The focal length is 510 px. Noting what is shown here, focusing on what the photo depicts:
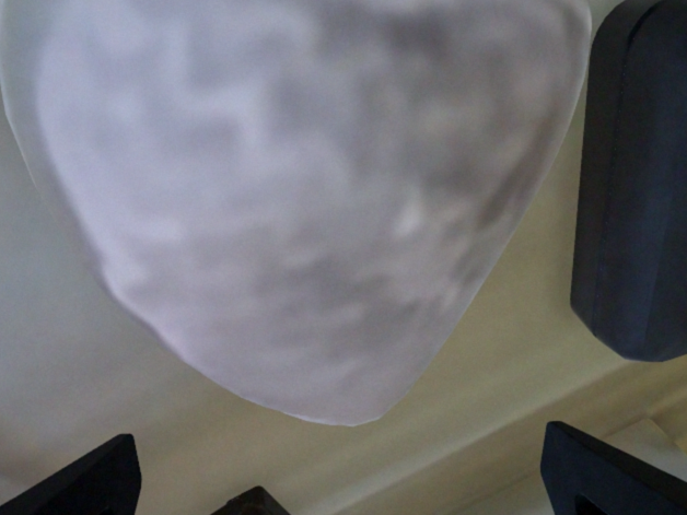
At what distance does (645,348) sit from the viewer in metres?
0.167

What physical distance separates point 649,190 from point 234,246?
0.384 feet

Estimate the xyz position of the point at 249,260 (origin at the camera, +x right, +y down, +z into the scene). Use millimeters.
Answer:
(-16, 1, 84)

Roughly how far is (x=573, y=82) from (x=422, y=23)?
31 millimetres

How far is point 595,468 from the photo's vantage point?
92 millimetres

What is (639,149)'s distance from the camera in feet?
0.451

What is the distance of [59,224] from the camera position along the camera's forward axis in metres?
0.079

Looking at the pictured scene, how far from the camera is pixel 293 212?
78mm

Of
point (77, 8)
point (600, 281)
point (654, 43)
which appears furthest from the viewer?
point (600, 281)

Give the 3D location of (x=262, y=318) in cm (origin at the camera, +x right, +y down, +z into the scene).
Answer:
(-1.5, 1.1, 9.4)

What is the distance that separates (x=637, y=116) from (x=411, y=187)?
0.294 feet

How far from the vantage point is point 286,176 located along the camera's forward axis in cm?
7.4

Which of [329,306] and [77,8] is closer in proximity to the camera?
[77,8]

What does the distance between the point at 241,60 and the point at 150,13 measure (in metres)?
0.013

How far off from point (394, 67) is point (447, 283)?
45 mm

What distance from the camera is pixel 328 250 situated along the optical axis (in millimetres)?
85

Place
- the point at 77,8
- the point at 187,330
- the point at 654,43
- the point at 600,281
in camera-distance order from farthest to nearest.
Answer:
the point at 600,281, the point at 654,43, the point at 187,330, the point at 77,8

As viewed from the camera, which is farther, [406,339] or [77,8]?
[406,339]

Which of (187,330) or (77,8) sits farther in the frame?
(187,330)

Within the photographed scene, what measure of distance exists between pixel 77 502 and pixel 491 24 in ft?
0.324

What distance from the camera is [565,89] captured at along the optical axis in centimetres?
8.2

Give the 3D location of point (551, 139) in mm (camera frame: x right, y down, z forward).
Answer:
(35, -20, 86)

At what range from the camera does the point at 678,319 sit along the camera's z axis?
0.162 metres
